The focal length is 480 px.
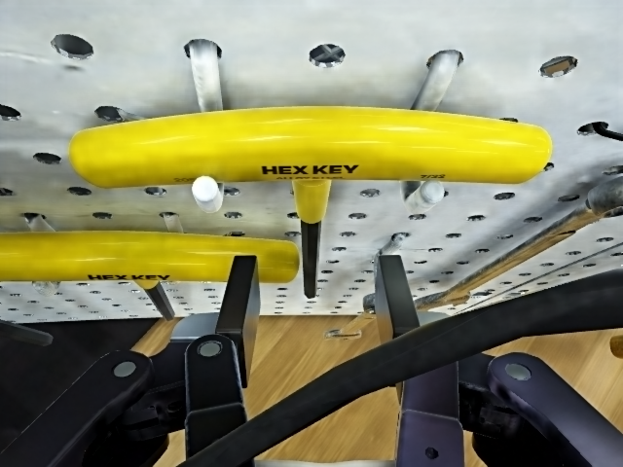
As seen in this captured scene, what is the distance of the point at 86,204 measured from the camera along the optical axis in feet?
0.583

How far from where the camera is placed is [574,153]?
14.6 cm

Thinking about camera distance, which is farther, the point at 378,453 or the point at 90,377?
the point at 378,453

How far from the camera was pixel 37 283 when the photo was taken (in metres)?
0.189

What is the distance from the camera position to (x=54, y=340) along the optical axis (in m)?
1.121

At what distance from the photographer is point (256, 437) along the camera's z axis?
6.9 cm

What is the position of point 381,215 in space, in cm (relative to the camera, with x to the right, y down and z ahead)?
(2.9, -0.7, 19.9)

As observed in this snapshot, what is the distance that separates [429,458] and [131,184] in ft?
0.274

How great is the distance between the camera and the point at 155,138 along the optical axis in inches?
3.94

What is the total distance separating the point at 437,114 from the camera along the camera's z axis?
102 mm

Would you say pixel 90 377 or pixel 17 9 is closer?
pixel 17 9

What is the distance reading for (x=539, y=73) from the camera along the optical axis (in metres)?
0.107

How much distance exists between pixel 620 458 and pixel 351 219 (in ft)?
0.426

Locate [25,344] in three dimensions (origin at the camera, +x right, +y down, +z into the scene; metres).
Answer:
(-0.657, 0.256, 1.113)

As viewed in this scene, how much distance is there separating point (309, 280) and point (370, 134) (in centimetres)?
12.4

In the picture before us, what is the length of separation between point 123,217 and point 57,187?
34mm

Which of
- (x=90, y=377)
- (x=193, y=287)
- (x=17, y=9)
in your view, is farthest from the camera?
(x=193, y=287)
